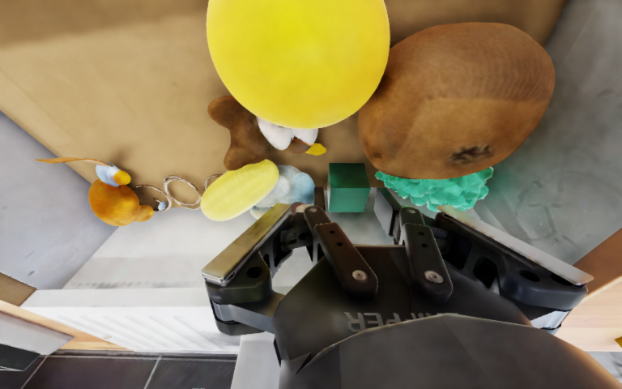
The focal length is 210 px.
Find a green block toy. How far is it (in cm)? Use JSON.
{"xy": [352, 189], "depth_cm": 15.3}
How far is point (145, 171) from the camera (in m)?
0.174
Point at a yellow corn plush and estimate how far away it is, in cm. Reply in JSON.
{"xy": [234, 190], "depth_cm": 14.5}
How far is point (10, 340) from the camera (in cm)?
15.3
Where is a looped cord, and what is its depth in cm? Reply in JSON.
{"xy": [197, 190], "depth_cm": 17.5}
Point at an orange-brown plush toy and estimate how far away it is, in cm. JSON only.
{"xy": [120, 211], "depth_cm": 16.8}
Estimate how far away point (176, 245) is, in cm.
17.9
